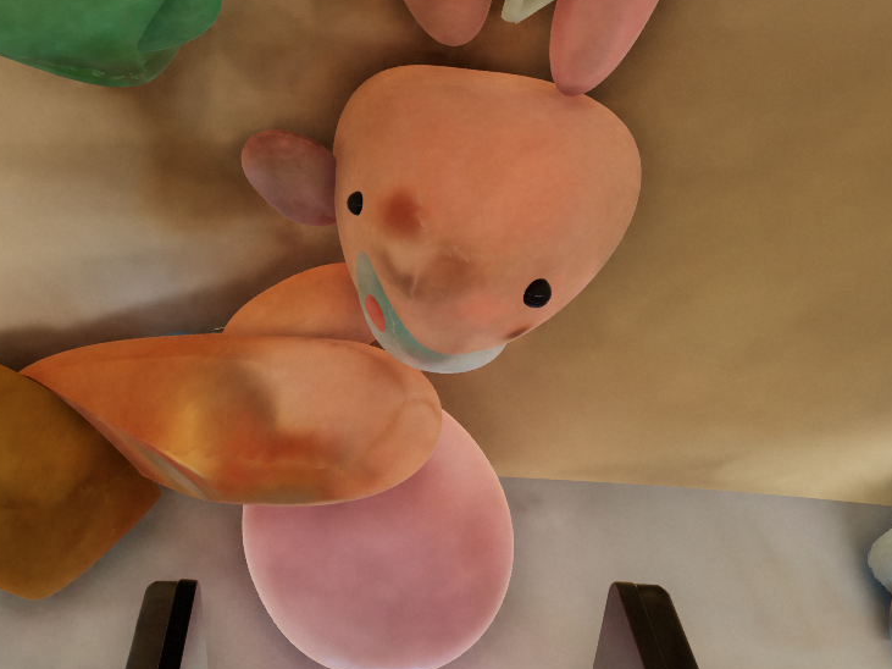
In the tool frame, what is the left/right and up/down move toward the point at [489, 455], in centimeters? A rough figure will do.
right 2 centimetres and down 2 centimetres
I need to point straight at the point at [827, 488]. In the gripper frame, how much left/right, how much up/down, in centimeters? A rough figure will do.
right 9 centimetres and down 3 centimetres
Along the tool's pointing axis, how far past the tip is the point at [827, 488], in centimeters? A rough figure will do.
~5 centimetres
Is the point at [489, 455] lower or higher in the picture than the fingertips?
higher
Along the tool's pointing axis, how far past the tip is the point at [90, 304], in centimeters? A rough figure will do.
~4 centimetres
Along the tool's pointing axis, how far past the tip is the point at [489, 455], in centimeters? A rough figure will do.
~5 centimetres
